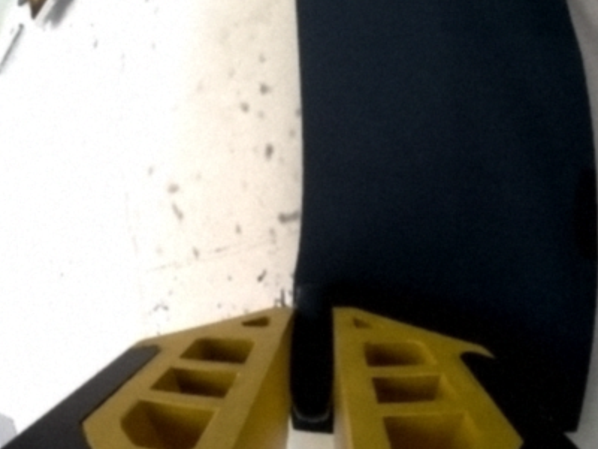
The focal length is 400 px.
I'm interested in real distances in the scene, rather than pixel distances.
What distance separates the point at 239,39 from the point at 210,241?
0.086 m

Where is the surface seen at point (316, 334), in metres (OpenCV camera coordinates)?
(0.004, 0.023, 0.082)

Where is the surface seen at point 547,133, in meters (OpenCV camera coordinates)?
(0.064, -0.023, 0.088)

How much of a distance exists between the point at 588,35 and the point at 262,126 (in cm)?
11.8

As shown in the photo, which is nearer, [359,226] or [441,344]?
[441,344]

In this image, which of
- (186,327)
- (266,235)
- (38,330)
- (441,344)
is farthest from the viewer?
(38,330)

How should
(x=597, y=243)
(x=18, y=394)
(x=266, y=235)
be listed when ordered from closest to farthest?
(x=597, y=243) < (x=266, y=235) < (x=18, y=394)

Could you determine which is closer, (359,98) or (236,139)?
(359,98)

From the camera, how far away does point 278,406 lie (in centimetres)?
6.9

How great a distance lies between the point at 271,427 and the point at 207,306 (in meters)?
0.108

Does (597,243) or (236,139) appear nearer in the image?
(597,243)

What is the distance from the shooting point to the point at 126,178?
0.199 m

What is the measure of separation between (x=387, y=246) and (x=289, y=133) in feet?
0.209

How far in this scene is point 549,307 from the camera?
0.295 feet

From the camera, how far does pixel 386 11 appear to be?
0.093 meters

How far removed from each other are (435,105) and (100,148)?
196 millimetres

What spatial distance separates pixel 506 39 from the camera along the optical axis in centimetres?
8.7

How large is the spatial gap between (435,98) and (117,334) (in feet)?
0.652

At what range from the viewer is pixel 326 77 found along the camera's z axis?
100 mm

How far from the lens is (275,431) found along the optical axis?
6.6 cm

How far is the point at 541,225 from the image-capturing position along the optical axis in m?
0.091

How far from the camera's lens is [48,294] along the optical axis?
261 mm

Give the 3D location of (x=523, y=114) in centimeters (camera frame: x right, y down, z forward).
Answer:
(5.7, -2.7, 8.9)
